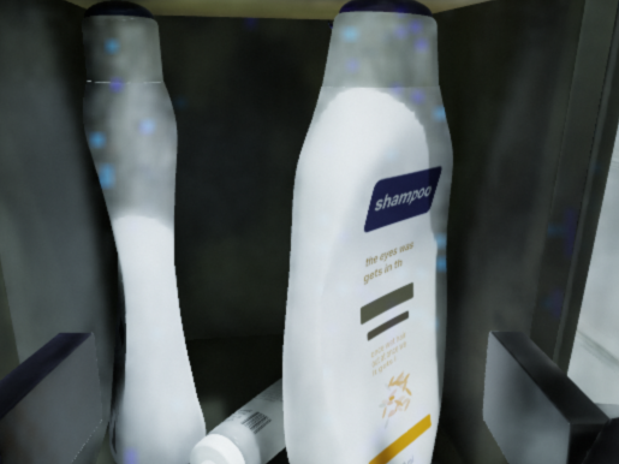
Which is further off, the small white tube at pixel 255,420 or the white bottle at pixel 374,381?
the small white tube
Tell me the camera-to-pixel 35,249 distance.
203 mm
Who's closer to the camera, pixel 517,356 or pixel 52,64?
pixel 517,356
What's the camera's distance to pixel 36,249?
204 mm
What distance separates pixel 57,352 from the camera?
102 mm
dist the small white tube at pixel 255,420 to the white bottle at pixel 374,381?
73 mm
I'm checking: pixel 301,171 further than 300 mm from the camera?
no
